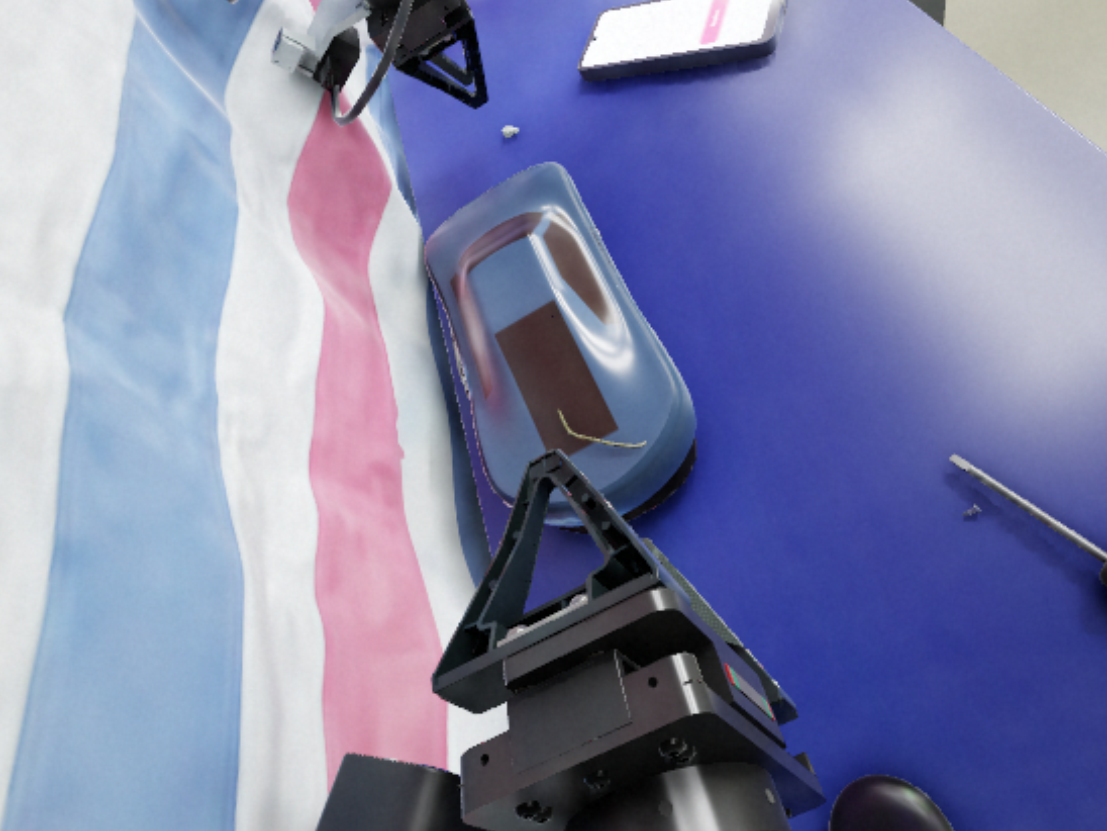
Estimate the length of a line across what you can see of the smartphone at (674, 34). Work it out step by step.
Real size ≈ 17.0 cm
Edge pixels: (582, 52), (785, 13)
Size in the image = √((785 - 582)² + (52 - 13)²) = 207 px
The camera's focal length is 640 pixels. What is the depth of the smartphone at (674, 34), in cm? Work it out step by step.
Distance from the camera = focal length · real size / size in the image = 640 · 17.0 / 207 = 52.6 cm
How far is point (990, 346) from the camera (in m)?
0.326
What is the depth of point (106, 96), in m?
0.272
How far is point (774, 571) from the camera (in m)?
0.317
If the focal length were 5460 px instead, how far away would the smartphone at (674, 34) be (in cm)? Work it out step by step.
Distance from the camera = focal length · real size / size in the image = 5460 · 17.0 / 207 = 448.4 cm
